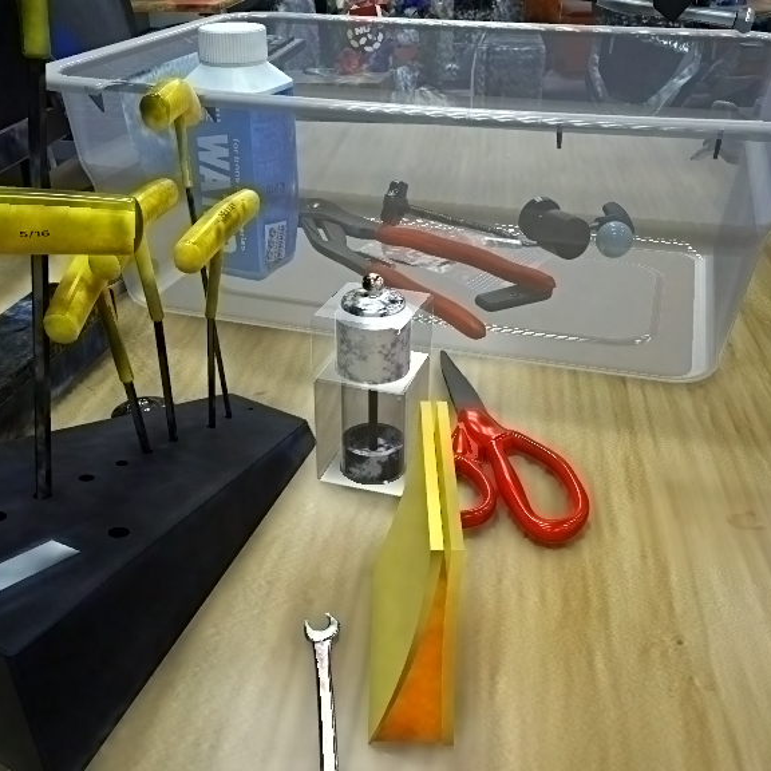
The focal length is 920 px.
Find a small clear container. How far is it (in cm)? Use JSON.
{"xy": [354, 419], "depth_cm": 37.1}
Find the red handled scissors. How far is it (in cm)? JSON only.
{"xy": [479, 429], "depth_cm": 41.4}
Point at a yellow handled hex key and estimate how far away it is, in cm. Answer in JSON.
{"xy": [101, 221], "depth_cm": 25.7}
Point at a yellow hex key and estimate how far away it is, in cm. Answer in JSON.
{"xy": [59, 324], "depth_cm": 29.1}
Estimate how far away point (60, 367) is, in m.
0.46
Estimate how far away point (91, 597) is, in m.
0.27
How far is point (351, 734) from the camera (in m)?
0.28
